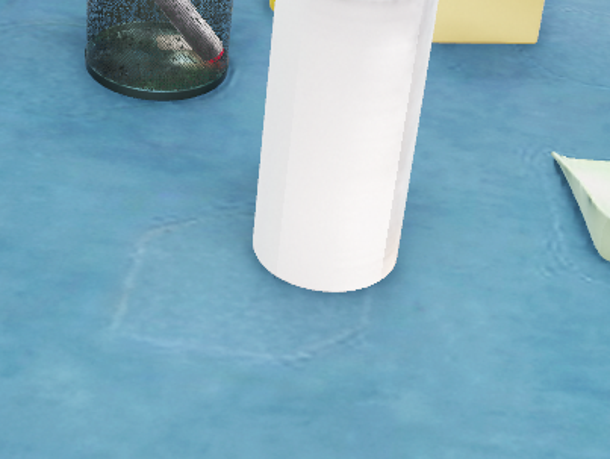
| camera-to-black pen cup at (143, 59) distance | 1.02 metres. |
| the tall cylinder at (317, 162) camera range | 0.81 metres. |
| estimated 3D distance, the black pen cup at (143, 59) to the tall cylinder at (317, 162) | 0.24 metres. |
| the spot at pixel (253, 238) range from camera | 0.87 metres. |
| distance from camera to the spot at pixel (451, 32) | 1.07 metres. |
